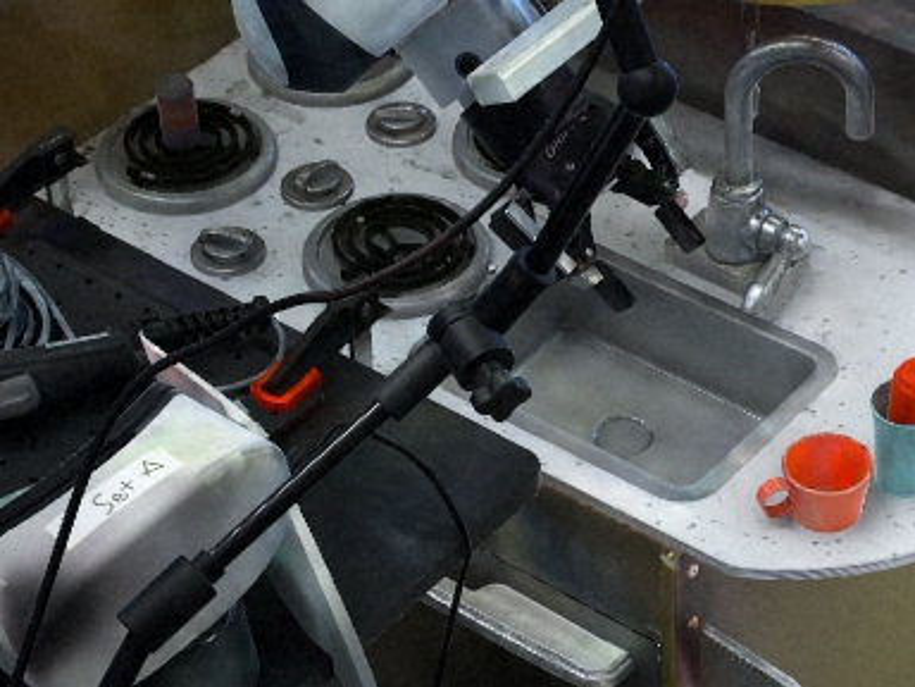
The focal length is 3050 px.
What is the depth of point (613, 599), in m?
2.017
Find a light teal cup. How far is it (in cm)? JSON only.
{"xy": [892, 463], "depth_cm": 194.4}
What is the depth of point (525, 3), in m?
1.955
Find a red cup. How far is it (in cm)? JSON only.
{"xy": [816, 478], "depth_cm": 196.7}
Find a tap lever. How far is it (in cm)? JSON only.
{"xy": [758, 294], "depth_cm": 207.6}
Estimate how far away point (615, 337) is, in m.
2.179
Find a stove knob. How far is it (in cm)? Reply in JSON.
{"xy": [229, 251], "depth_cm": 215.2}
